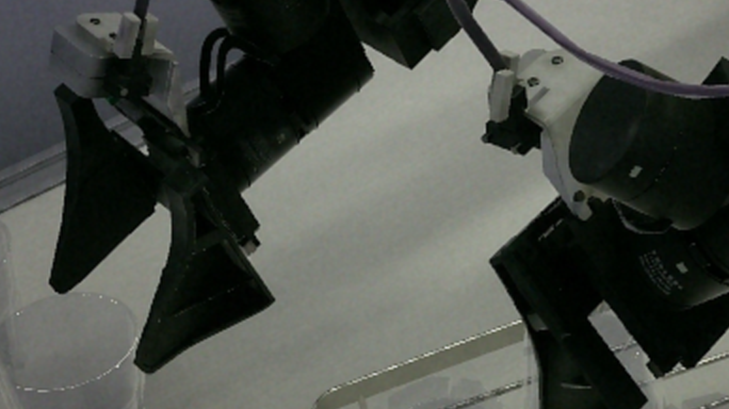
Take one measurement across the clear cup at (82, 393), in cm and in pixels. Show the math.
Real size ≈ 7.3 cm
Endpoints: (7, 405), (143, 385)
Size in the image = sqrt((143 - 7)^2 + (405 - 385)^2) = 137 px
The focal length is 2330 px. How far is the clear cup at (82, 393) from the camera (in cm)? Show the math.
Depth = focal length * real size / size in the image = 2330 * 7.3 / 137 = 124.2 cm
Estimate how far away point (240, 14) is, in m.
1.223
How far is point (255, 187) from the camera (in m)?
1.515
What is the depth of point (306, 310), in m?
1.412
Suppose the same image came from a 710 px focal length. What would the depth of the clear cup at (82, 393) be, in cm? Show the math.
Depth = focal length * real size / size in the image = 710 * 7.3 / 137 = 37.8 cm
